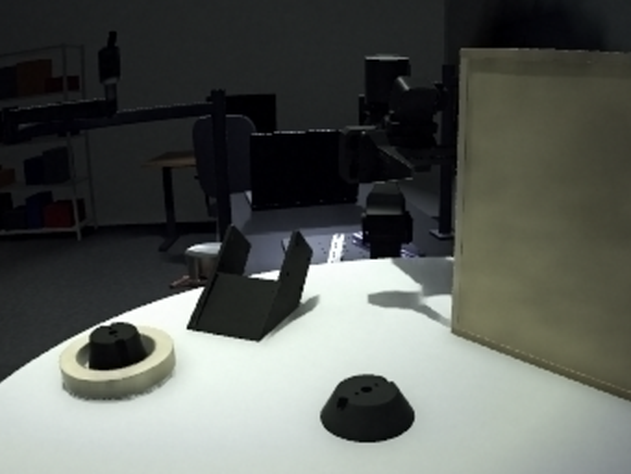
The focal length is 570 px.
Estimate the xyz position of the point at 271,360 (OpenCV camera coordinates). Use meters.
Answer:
(-0.043, 0.115, 0.522)

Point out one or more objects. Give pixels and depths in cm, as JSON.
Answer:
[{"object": "cream white masking tape", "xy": [161, 341], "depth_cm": 52.4}, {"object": "black angular holder", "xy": [250, 310], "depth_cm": 58.4}]

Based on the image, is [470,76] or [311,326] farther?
[311,326]

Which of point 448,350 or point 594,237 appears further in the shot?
point 448,350

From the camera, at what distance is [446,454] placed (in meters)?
0.37

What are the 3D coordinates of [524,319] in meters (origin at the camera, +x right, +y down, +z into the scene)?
(0.188, 0.074, 0.482)

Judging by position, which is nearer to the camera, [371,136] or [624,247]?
[624,247]

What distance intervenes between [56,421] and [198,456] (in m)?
0.14

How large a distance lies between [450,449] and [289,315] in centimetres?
28.1

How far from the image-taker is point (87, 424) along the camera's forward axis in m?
0.42

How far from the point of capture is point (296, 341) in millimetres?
558

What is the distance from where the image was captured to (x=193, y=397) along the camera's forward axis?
0.46 metres

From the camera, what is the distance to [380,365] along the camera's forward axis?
0.50 m

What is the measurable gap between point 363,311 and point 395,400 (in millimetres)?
219

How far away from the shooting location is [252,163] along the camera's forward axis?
5.452 ft

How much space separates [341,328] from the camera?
0.58 meters

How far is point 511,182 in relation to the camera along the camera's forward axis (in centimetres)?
46.7

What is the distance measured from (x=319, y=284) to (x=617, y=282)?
0.39m
